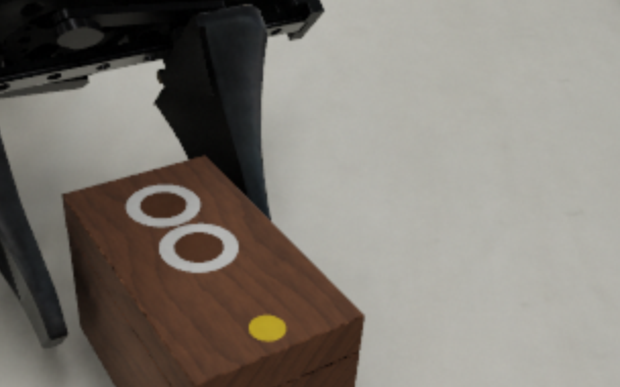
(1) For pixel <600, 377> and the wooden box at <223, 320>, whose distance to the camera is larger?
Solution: pixel <600, 377>
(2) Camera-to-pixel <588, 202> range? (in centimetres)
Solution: 31.0 cm
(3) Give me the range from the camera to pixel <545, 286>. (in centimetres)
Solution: 26.7 cm
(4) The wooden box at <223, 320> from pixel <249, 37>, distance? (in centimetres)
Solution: 9.5 cm
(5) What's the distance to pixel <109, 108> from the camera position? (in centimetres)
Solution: 34.7 cm
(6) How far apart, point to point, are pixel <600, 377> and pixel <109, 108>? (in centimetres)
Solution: 22.1 cm
